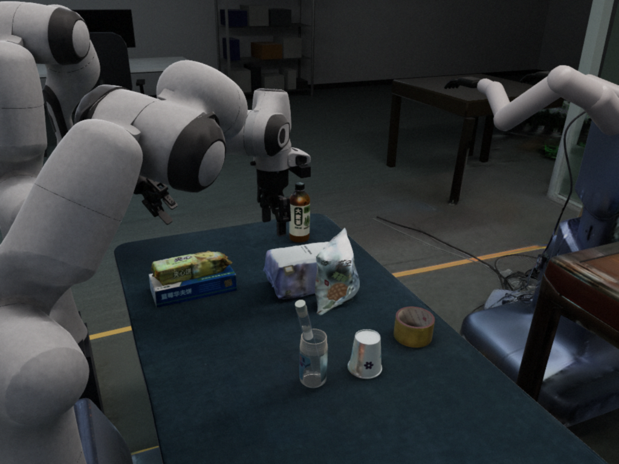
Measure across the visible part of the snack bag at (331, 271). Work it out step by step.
Real size ≈ 10.4 cm
Edge pixels: (316, 273), (355, 269)
Size in the image = sqrt((355 - 316)^2 + (273 - 269)^2) = 39 px
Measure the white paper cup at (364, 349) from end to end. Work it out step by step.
Real size ≈ 10.3 cm
Edge pixels: (364, 329), (364, 378)
Size in the image = 378 - 329 = 49 px
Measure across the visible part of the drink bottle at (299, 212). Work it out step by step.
Real size ≈ 17.0 cm
Edge pixels: (299, 242), (300, 190)
Size in the image = sqrt((300 - 299)^2 + (242 - 190)^2) = 52 px
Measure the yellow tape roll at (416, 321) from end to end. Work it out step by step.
Real size ≈ 8.8 cm
Edge pixels: (394, 324), (433, 329)
Size in the image = sqrt((433 - 394)^2 + (329 - 324)^2) = 39 px
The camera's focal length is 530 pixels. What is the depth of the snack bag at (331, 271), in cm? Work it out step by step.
Distance from the camera = focal length * real size / size in the image = 530 * 10.4 / 39 = 141.3 cm
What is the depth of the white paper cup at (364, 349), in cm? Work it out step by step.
Distance from the camera = focal length * real size / size in the image = 530 * 10.3 / 49 = 111.4 cm
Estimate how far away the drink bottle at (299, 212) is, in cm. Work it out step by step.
Distance from the camera = focal length * real size / size in the image = 530 * 17.0 / 52 = 173.3 cm
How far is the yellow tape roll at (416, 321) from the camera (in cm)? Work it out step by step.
Distance from the camera = focal length * real size / size in the image = 530 * 8.8 / 39 = 119.6 cm
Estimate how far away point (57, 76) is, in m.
1.157
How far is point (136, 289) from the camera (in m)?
1.437
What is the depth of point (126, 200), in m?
0.665
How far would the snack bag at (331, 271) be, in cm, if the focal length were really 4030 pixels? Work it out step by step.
Distance from the camera = focal length * real size / size in the image = 4030 * 10.4 / 39 = 1074.7 cm
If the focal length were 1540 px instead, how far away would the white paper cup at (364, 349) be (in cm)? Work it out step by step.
Distance from the camera = focal length * real size / size in the image = 1540 * 10.3 / 49 = 323.7 cm
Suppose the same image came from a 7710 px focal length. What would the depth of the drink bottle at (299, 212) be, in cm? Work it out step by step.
Distance from the camera = focal length * real size / size in the image = 7710 * 17.0 / 52 = 2520.6 cm
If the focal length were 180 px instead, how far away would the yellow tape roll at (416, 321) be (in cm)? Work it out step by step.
Distance from the camera = focal length * real size / size in the image = 180 * 8.8 / 39 = 40.6 cm
